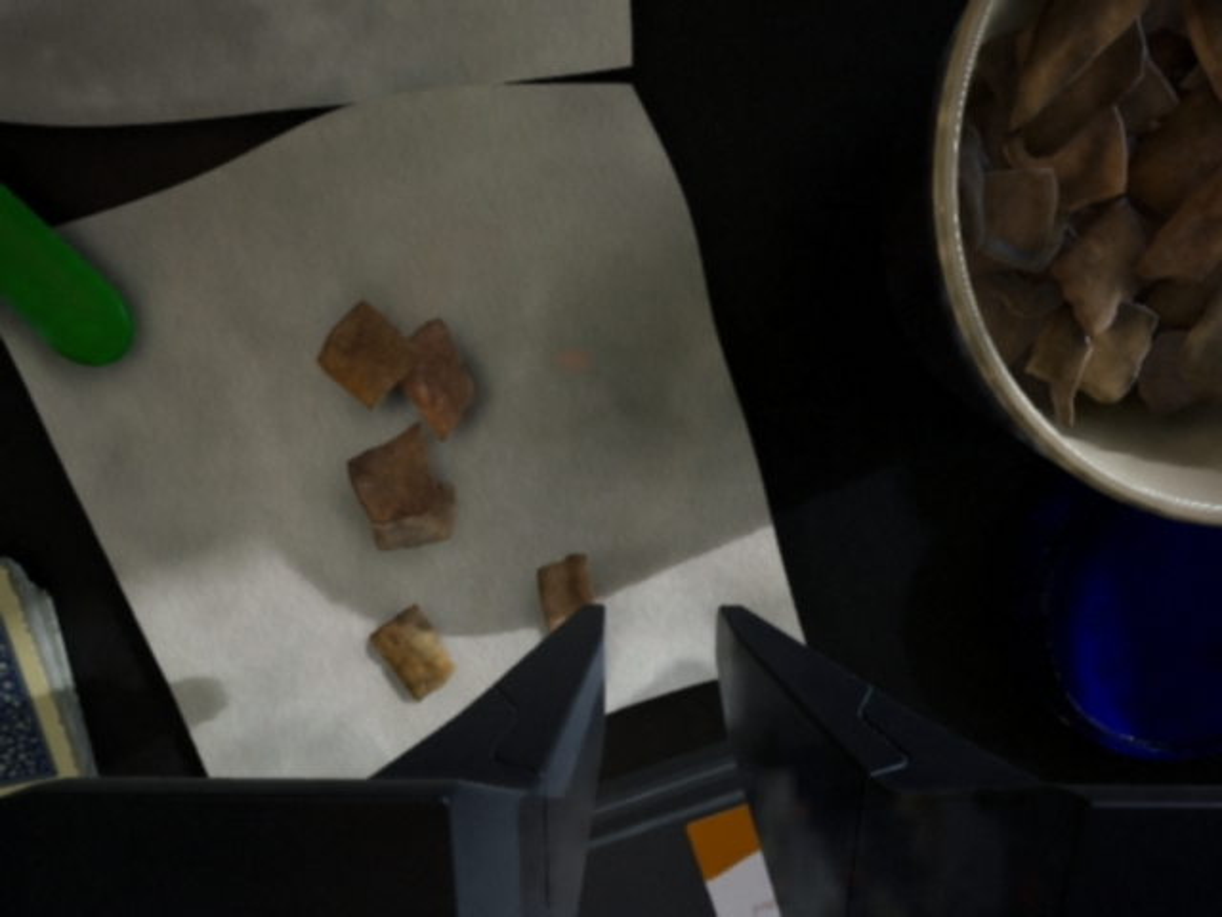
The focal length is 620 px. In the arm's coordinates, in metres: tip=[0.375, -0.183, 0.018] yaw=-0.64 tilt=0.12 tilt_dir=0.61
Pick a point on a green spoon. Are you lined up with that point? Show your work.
Green spoon: pixel (77, 304)
Spot straight below the gripper: (638, 547)
Error right in the image ~ -0.130 m
Error up in the image ~ 0.060 m
Image right, in the arm's axes = (cos(yaw), sin(yaw)) = (cos(-0.64), sin(-0.64)) = (0.802, -0.597)
Image up, in the arm's axes = (-sin(yaw), cos(yaw)) = (0.597, 0.802)
Move = error right * image right + error up * image up = -0.130 * (0.802, -0.597) + 0.060 * (0.597, 0.802) = (-0.068, 0.126) m
Target = tip + move = (0.375, -0.183) + (-0.068, 0.126) = (0.307, -0.057) m
Distance to move = sqrt((-0.068)**2 + 0.126**2) = 0.143 m
Lined up (within 0.02 m)? 0.143 >= 0.02, so no
